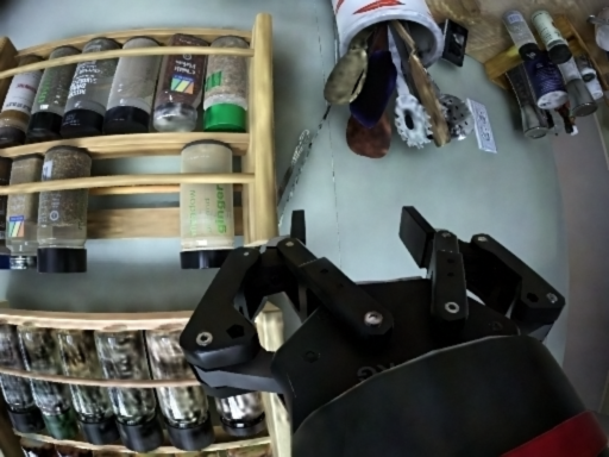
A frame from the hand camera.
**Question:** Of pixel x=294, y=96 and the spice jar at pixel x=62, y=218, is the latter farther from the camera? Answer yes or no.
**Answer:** no

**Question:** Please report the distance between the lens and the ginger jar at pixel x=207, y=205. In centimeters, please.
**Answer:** 21.0 centimetres

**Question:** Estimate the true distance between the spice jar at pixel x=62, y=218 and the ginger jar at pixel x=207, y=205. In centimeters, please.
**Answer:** 12.6 centimetres

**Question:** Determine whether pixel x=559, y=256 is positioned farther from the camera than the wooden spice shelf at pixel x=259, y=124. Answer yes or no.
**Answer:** yes

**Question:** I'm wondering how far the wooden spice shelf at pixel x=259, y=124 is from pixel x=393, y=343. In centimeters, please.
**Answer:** 19.0 centimetres

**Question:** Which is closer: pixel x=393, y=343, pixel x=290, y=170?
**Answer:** pixel x=393, y=343

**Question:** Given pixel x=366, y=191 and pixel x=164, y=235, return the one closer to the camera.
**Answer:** pixel x=164, y=235

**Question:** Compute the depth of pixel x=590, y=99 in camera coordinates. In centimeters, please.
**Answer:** 29.9 centimetres

